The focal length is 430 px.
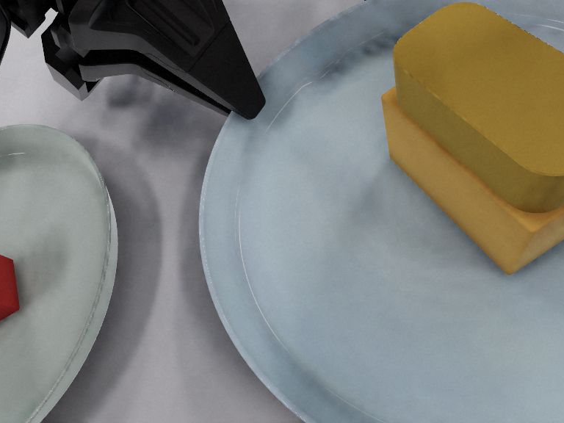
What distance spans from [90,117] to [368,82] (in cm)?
16.7

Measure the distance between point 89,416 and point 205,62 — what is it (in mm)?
153

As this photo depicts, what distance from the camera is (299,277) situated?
16.3 cm

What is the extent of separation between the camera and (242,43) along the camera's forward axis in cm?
24.6

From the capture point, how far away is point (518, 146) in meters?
0.100

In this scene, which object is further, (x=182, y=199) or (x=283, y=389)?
(x=182, y=199)

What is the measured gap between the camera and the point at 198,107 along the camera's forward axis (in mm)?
234

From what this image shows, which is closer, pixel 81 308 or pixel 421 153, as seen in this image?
pixel 421 153

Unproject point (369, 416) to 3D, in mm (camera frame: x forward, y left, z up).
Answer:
(136, -27, -64)

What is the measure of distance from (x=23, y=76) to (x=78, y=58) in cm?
8.6

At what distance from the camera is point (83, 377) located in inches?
7.18

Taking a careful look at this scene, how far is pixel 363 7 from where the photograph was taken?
190mm

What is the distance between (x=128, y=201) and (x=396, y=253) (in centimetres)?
13.7

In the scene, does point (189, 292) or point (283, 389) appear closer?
point (283, 389)

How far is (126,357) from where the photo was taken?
181mm

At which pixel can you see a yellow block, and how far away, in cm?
(520, 171), 10.0 cm

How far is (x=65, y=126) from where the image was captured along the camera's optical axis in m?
0.257

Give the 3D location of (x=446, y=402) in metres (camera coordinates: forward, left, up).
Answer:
(0.134, -0.050, -0.058)
